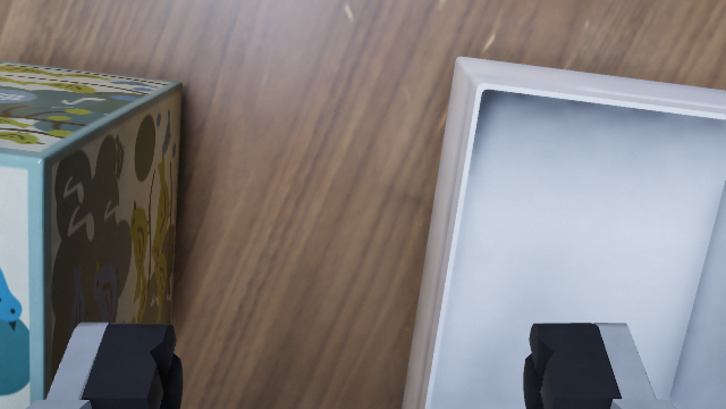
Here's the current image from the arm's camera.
nearer the camera, the spot at (296, 408) or the spot at (537, 34): spot at (537, 34)
nearer the camera, the spot at (168, 258) or the spot at (431, 340): spot at (431, 340)
sensor-to-spot at (511, 294) distance (inches): 12.6
